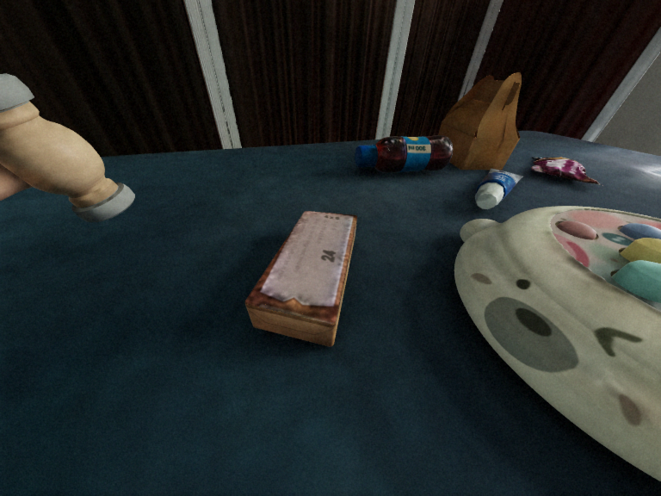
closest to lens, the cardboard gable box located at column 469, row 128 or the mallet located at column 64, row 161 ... the mallet
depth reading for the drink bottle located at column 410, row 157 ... 34.2 cm
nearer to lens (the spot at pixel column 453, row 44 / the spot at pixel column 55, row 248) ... the spot at pixel column 55, row 248
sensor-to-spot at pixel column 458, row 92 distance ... 108.0 cm
